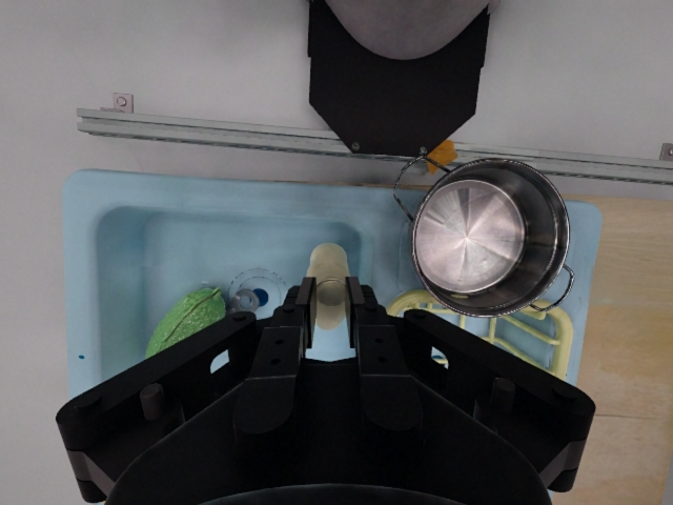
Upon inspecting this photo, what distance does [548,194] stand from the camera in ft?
0.574

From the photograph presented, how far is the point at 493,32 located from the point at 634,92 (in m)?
0.159

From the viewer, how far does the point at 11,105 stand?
0.280 meters

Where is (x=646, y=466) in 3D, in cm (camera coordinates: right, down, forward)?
(36.7, 25.3, 33.6)

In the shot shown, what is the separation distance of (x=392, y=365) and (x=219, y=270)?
0.761 ft

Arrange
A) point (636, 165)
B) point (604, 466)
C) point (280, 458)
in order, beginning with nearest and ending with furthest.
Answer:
point (280, 458), point (636, 165), point (604, 466)

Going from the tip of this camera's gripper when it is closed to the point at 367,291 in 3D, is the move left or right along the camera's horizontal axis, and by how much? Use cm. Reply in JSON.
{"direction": "right", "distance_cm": 1.9}

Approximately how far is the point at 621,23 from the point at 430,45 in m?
0.207

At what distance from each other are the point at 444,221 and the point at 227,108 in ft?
0.778

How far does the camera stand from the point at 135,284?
0.247 metres

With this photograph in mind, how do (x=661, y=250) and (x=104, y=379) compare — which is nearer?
(x=104, y=379)

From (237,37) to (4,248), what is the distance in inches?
12.86

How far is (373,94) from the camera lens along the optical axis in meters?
0.263

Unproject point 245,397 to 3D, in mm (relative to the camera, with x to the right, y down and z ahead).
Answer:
(-19, 31, 61)

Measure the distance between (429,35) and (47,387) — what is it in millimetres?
531

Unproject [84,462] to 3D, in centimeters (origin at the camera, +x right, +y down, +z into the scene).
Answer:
(-5.9, 4.9, 6.6)

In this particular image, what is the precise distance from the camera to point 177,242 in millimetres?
264

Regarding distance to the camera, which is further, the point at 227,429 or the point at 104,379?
the point at 104,379

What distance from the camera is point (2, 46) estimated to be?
273 mm

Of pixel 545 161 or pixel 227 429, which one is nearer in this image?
pixel 227 429

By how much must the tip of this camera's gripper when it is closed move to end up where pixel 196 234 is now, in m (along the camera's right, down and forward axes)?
(-0.127, -0.042, 0.109)

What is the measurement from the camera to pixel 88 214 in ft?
0.655

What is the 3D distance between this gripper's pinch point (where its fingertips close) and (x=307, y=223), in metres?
0.120

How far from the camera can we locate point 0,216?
0.295 m

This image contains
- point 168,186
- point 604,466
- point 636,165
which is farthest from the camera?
point 604,466

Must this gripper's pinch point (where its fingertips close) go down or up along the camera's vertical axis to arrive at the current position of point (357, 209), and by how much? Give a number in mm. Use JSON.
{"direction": "up", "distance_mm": 55}

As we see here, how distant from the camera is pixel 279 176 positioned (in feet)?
0.966
